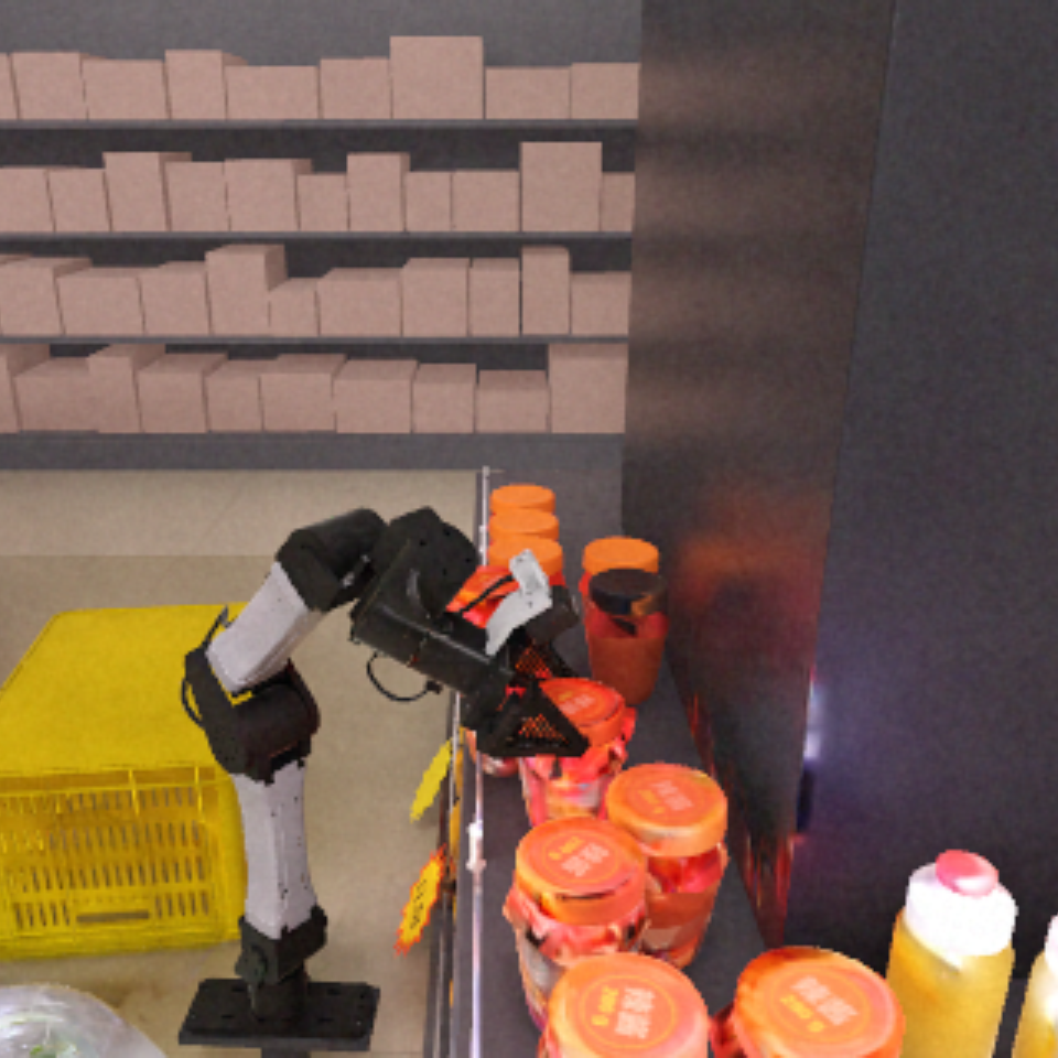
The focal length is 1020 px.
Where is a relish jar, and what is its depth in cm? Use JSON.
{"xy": [626, 659], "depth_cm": 107.2}
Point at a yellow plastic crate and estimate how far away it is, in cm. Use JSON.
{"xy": [97, 712], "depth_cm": 144.0}
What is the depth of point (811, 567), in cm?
65.5
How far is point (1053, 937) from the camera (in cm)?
58.6
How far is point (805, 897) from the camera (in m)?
0.72
